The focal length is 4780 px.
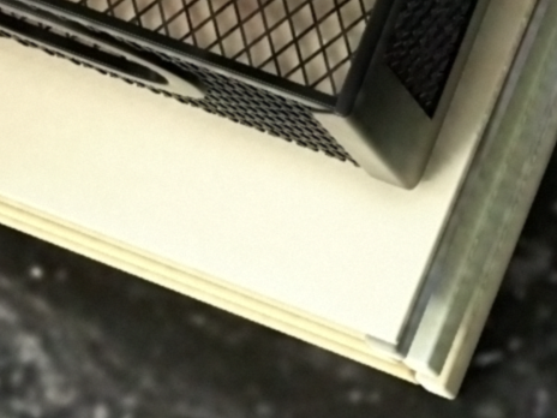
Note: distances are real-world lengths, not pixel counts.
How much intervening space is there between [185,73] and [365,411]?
0.103 metres

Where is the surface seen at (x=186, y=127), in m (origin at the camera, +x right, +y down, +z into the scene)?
(-0.013, -0.011, 0.664)

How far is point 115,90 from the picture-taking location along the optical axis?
0.667 m

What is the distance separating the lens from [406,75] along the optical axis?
62.5 cm

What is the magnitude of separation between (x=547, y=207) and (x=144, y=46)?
0.115 metres

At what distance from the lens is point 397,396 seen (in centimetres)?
71.3

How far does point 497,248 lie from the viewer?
0.700 m

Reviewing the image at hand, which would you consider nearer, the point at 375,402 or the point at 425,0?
the point at 425,0

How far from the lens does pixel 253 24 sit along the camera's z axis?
66.5cm

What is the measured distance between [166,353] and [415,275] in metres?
0.075

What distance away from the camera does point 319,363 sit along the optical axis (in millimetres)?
715

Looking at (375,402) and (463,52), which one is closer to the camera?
(463,52)

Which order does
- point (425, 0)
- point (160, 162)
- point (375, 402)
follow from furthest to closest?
point (375, 402)
point (160, 162)
point (425, 0)

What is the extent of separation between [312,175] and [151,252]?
2.5 centimetres

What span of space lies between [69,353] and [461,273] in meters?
0.074

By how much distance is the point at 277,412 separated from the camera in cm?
71.5

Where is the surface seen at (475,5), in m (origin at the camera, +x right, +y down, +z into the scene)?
(0.027, -0.028, 0.650)

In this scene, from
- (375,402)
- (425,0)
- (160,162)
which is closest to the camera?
(425,0)

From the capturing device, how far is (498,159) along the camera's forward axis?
679 millimetres

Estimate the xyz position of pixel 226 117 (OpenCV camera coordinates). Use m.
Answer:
(-0.007, -0.013, 0.660)

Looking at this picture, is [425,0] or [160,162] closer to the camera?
[425,0]

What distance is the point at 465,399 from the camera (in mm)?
711

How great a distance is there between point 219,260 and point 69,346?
0.223 ft
